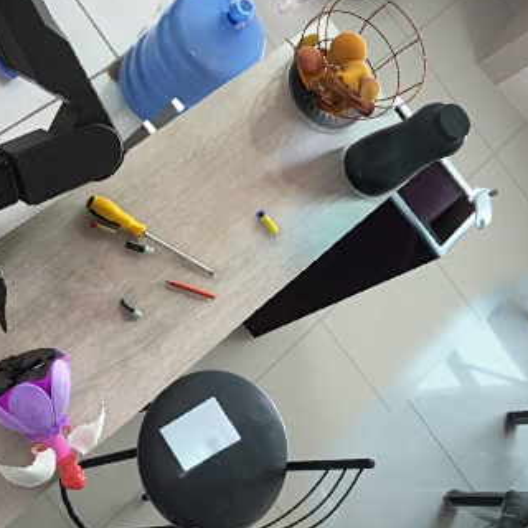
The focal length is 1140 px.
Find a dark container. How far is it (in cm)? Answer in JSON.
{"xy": [443, 134], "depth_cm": 201.5}
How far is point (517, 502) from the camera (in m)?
2.865
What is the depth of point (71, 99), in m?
1.711
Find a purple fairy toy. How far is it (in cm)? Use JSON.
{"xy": [47, 390], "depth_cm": 167.8}
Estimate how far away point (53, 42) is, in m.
1.676
